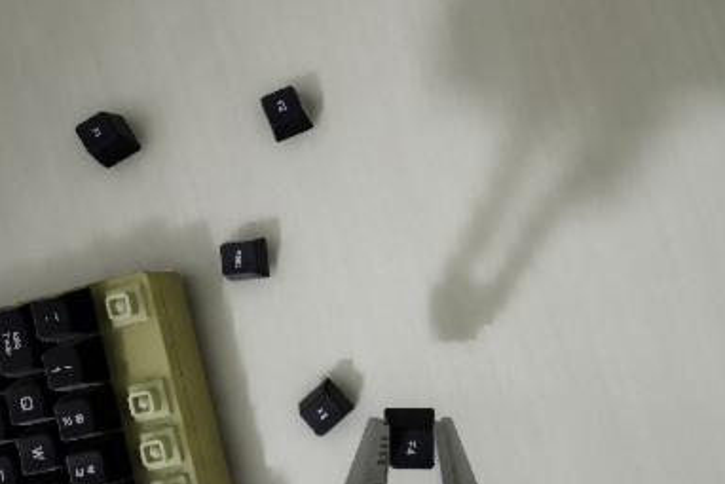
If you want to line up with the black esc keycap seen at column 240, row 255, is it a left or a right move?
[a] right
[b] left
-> b
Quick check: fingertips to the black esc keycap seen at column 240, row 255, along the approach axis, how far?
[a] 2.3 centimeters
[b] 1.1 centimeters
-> a
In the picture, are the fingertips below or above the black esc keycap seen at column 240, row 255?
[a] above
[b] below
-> b
